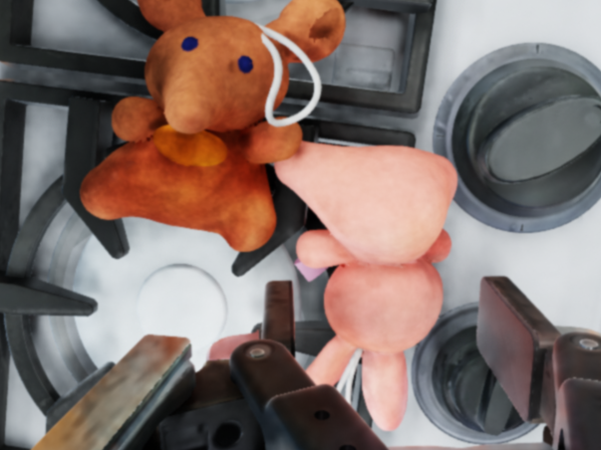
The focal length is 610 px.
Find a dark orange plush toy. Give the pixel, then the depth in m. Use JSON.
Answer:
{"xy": [208, 133], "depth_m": 0.155}

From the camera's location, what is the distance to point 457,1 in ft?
0.637

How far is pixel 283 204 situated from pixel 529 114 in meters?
0.076

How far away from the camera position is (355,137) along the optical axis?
19.0 cm

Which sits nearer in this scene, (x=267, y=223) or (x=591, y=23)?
(x=267, y=223)

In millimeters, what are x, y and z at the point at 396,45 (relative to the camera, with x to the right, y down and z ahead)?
(31, -58, 197)

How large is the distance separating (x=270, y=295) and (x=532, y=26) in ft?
0.397

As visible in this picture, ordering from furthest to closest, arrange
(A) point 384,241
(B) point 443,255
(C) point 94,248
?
(C) point 94,248 → (B) point 443,255 → (A) point 384,241

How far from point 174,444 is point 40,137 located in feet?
0.445

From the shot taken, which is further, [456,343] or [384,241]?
[456,343]

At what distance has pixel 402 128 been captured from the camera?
0.645 feet

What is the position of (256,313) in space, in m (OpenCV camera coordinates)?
(-0.015, 0.029, 0.205)

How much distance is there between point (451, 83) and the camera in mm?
198

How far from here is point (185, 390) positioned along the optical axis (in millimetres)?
111

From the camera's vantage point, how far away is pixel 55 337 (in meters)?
0.217

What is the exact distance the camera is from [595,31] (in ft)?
0.631

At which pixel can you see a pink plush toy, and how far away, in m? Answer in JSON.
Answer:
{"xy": [371, 230], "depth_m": 0.155}

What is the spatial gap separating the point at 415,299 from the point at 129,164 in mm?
84

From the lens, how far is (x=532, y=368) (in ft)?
0.434
